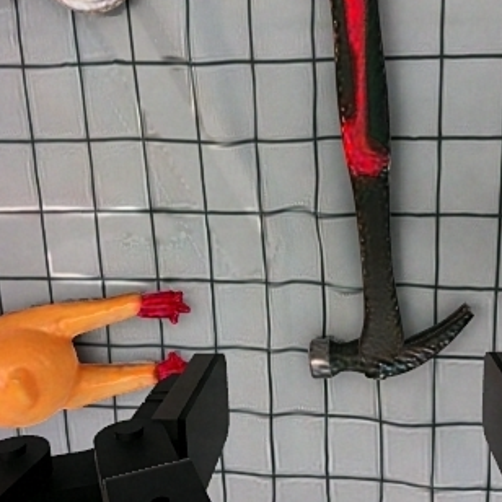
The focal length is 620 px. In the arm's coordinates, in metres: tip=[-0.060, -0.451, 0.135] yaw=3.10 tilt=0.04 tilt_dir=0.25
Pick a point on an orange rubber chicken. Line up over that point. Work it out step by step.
Orange rubber chicken: at (15, 361)
Where the gripper would land: (364, 222)
Error right in the image ≈ -0.210 m
Error up in the image ≈ -0.077 m
Image right, in the arm's axes = (cos(yaw), sin(yaw)) = (cos(3.10), sin(3.10)) = (-0.999, 0.042)
Image up, in the arm's axes = (-sin(yaw), cos(yaw)) = (-0.042, -0.999)
Move = error right × image right + error up × image up = -0.210 × (-0.999, 0.042) + (-0.077) × (-0.042, -0.999) = (0.213, 0.068) m
Target = tip + move = (-0.060, -0.451) + (0.213, 0.068) = (0.153, -0.383) m
Length of the move = √(0.213² + 0.068²) = 0.224 m
Lined up to begin with (within 0.02 m)? 0.224 ≥ 0.02, so no
